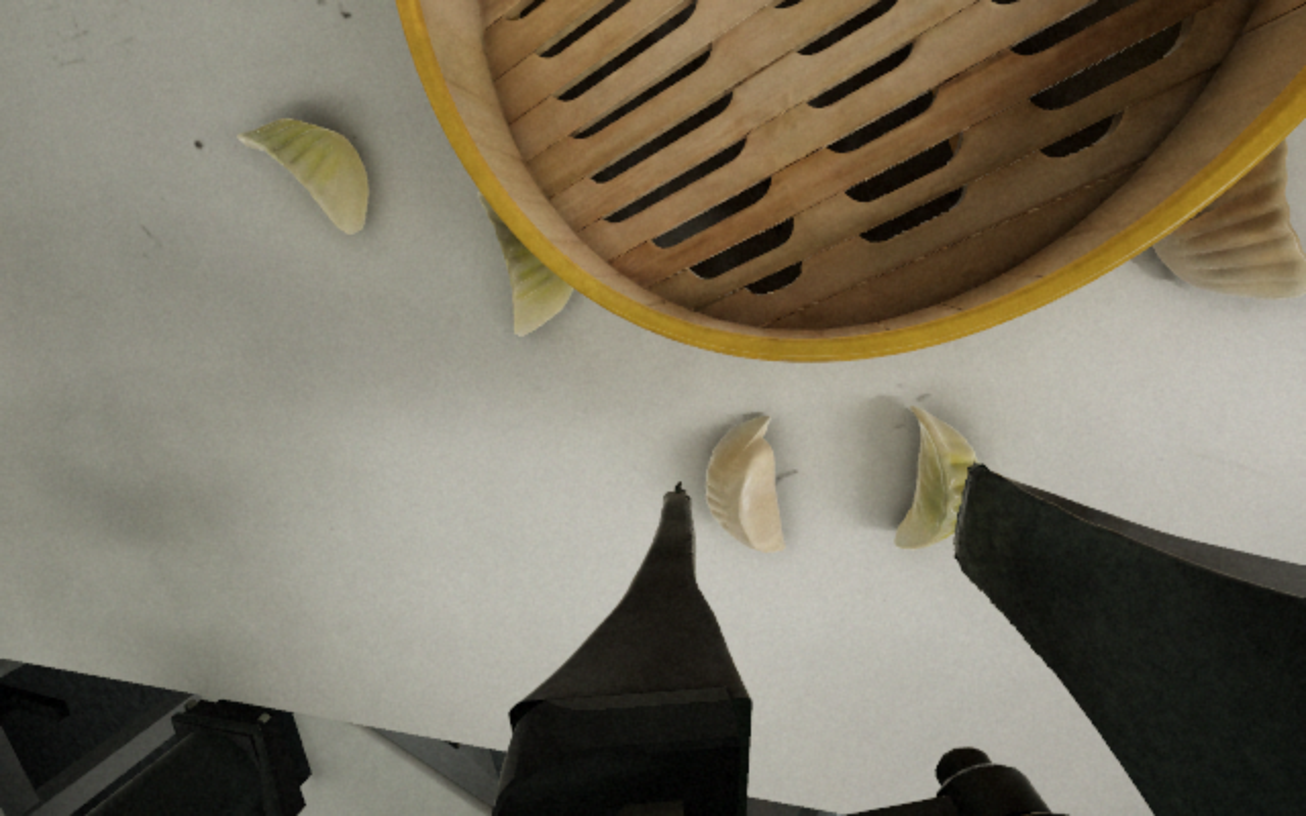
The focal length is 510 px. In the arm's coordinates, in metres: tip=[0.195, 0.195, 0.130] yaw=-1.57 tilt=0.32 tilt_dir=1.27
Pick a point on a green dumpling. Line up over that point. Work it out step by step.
Green dumpling: at (933, 474)
Spot straight below the gripper: (809, 411)
Error right in the image ≈ 0.041 m
Error up in the image ≈ -0.014 m
Image right, in the arm's axes = (cos(yaw), sin(yaw)) = (cos(-1.57), sin(-1.57)) = (0.001, -1.000)
Image up, in the arm's axes = (-sin(yaw), cos(yaw)) = (1.000, 0.001)
Move = error right × image right + error up × image up = 0.041 × (0.001, -1.000) + (-0.014) × (1.000, 0.001) = (-0.014, -0.041) m
Goal = tip + move = (0.195, 0.195) + (-0.014, -0.041) = (0.181, 0.154) m
Distance to move = √((-0.014)² + (-0.041)²) = 0.043 m
Lined up already (within 0.02 m)? 0.043 ≥ 0.02, so no
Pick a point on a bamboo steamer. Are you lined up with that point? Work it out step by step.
Bamboo steamer: at (494, 84)
Spot straight below the gripper: (809, 411)
Error right in the image ≈ -0.108 m
Error up in the image ≈ 0.119 m
Image right, in the arm's axes = (cos(yaw), sin(yaw)) = (cos(-1.57), sin(-1.57)) = (0.001, -1.000)
Image up, in the arm's axes = (-sin(yaw), cos(yaw)) = (1.000, 0.001)
Move = error right × image right + error up × image up = -0.108 × (0.001, -1.000) + 0.119 × (1.000, 0.001) = (0.119, 0.108) m
Goal = tip + move = (0.195, 0.195) + (0.119, 0.108) = (0.314, 0.303) m
Distance to move = √(0.119² + 0.108²) = 0.161 m
Lined up (within 0.02 m)? 0.161 ≥ 0.02, so no
